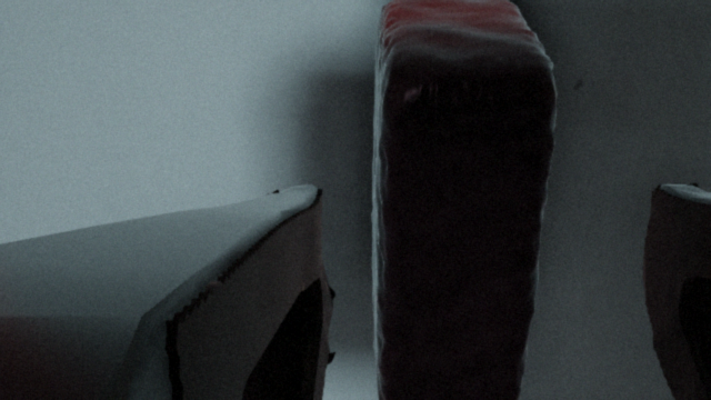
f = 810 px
Q1. what depth is the dark glossy block at (434, 123) at
Options: 5.7 centimeters | 10.8 centimeters
A1. 10.8 centimeters

Q2. Which one's nearer, the point at (236, 205) or the point at (171, 302)?
Options: the point at (171, 302) | the point at (236, 205)
A2. the point at (171, 302)

Q3. Can you tell me whether the point at (171, 118) or the point at (460, 77) is closer to the camera?
Options: the point at (171, 118) | the point at (460, 77)
A3. the point at (460, 77)

Q4. For this image, determine the depth of the point at (302, 159).
Options: 119.5 centimeters | 15.6 centimeters | 30.7 centimeters | 60.6 centimeters
A4. 15.6 centimeters

Q5. Looking at this photo, what's the depth of the point at (531, 270)?
Options: 18.7 centimeters | 12.0 centimeters
A5. 12.0 centimeters

